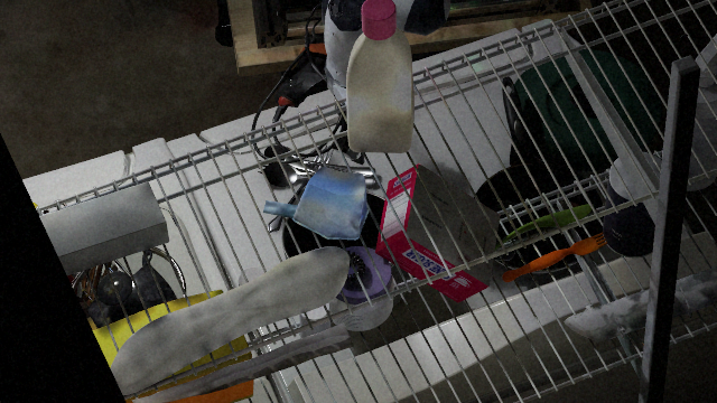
### Tell me the distance from the camera to the blue scoop at column 333, row 213. A rough figure will do. Use a full sentence.
The range from the camera to the blue scoop at column 333, row 213 is 3.2m.

### Which is at less depth: the point at column 226, row 209 or the long whitish-grey slab at column 305, row 277? Use a full sentence.
The point at column 226, row 209 and the long whitish-grey slab at column 305, row 277 differ in depth, and the closer of them is the long whitish-grey slab at column 305, row 277.

### Along the viewing direction, how far away is the grey box at column 80, row 236? A rough figure will do. Use a full sentence.
The grey box at column 80, row 236 is at a depth of 3.2m.

### Assess if the point at column 150, row 314 is at a larger distance from the camera than the point at column 169, row 1. Return a boolean.
False

